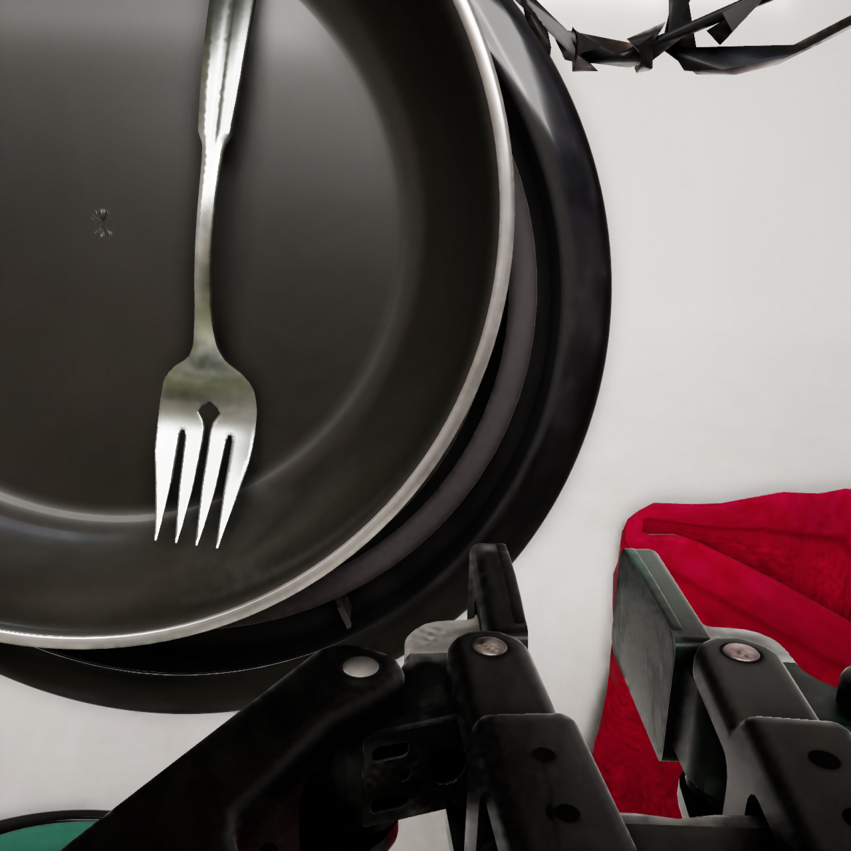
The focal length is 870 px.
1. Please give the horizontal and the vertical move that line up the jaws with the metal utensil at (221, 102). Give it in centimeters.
Shift 7.3 centimetres to the left and 9.7 centimetres up.
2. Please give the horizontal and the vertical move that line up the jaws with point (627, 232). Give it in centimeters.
Shift 3.3 centimetres to the right and 6.5 centimetres up.
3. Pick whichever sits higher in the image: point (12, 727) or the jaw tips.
The jaw tips are higher in the image.
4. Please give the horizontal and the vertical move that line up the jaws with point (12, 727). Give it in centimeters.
Shift 15.0 centimetres to the left and 8.2 centimetres down.
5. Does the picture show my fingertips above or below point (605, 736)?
The fingertips appear above point (605, 736) in the picture.
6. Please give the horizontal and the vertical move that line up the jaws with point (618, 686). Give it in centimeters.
Shift 3.3 centimetres to the right and 6.5 centimetres down.
